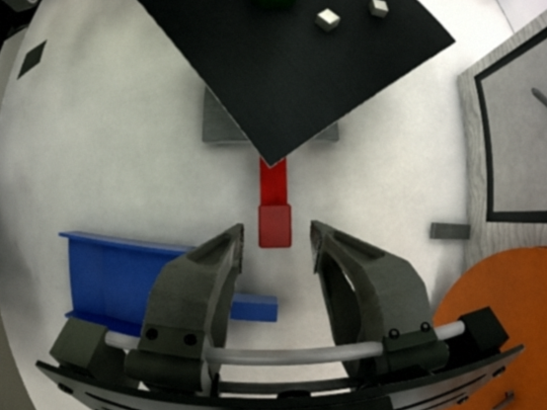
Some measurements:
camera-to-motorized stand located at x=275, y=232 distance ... 134 mm.
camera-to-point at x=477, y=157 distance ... 181 mm.
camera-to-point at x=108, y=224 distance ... 186 mm.
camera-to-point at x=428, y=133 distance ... 197 mm.
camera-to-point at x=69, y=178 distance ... 185 mm.
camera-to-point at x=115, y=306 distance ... 181 mm.
